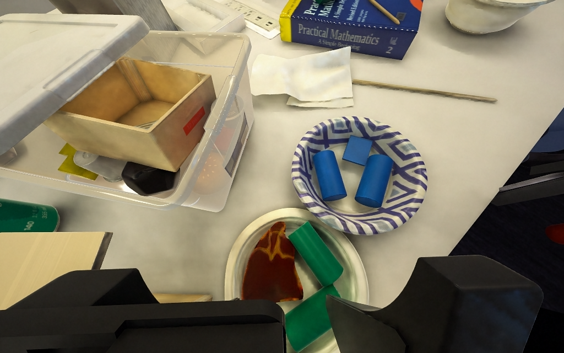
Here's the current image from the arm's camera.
How do the white napkin seen at 329,86 and the blue cylinder block seen at 334,186 compare, which is closer to the camera? The blue cylinder block.
How do the spot at pixel 165,104 and the small blue block seen at 358,152 compare, which is closer to the camera? The small blue block seen at 358,152.
How do the spot at pixel 46,305 and the spot at pixel 372,144 compare, which is closer to the camera? The spot at pixel 46,305.
How do the spot at pixel 532,221 and the spot at pixel 368,183 compare, which is closer to the camera? The spot at pixel 368,183.
From where this photo was taken, how far away is the spot at pixel 551,257? 770 mm.
